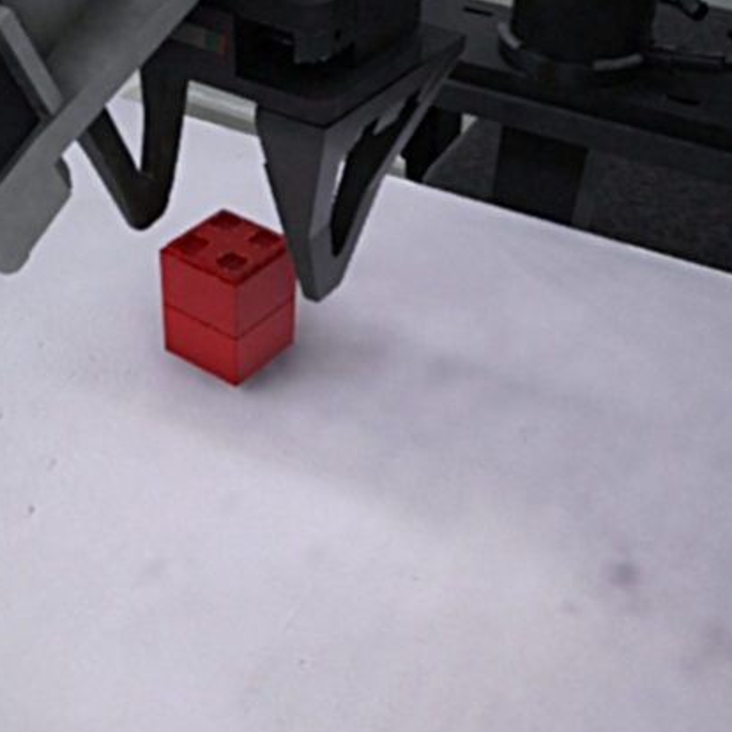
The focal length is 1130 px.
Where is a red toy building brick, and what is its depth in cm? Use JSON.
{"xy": [236, 292], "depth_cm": 33.5}
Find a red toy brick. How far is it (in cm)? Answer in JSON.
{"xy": [193, 331], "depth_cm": 35.8}
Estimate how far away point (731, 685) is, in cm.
28.4
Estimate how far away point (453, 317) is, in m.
0.39
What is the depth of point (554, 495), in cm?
33.0
